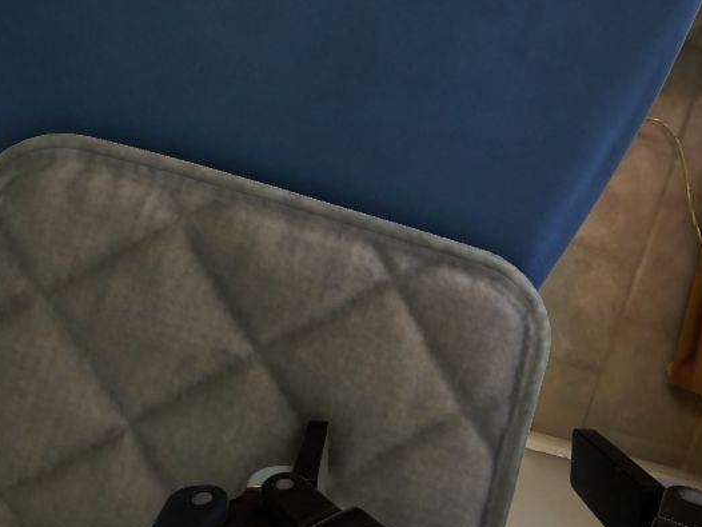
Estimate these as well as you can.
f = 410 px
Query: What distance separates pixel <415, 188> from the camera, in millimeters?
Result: Roughly 153 millimeters.
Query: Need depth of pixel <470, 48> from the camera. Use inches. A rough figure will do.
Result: Roughly 6 inches.
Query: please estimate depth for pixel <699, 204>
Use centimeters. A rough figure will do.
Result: Roughly 111 centimeters.
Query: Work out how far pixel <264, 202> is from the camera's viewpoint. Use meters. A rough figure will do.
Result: Roughly 0.14 meters.
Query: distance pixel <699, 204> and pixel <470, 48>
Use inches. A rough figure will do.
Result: Roughly 52 inches.
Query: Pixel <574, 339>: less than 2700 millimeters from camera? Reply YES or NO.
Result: YES.
